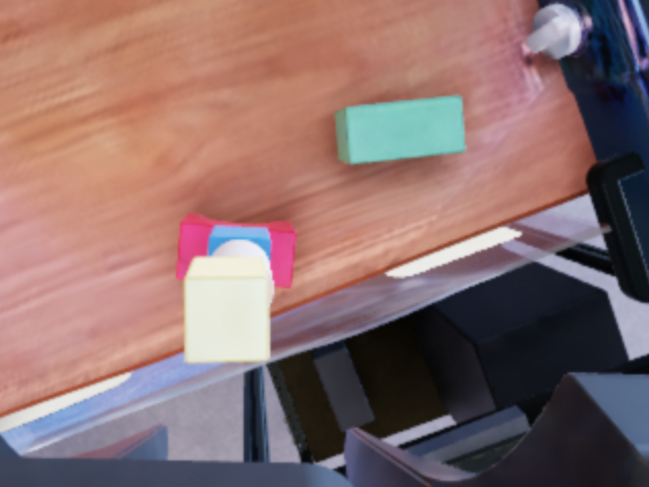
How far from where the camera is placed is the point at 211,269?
17.0cm

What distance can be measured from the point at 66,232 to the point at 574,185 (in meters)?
0.302

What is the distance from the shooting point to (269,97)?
0.265 m

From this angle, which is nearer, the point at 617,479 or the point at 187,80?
the point at 617,479

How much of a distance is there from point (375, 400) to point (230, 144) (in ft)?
2.382

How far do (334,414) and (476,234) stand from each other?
2.058ft

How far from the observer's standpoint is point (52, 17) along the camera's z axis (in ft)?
0.769

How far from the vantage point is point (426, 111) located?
0.824 ft

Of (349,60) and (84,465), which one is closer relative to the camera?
(84,465)

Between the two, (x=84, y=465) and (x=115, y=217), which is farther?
(x=115, y=217)

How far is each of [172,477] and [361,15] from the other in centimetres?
27.2

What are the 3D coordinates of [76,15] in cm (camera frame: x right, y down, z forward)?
(-13.9, -12.8, 23.6)

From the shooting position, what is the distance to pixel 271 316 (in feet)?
0.967

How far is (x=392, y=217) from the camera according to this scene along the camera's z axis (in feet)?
0.961

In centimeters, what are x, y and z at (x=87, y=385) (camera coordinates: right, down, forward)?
(-14.5, 8.3, 28.5)

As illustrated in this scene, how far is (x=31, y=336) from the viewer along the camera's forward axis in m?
0.271

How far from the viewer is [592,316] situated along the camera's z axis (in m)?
0.584
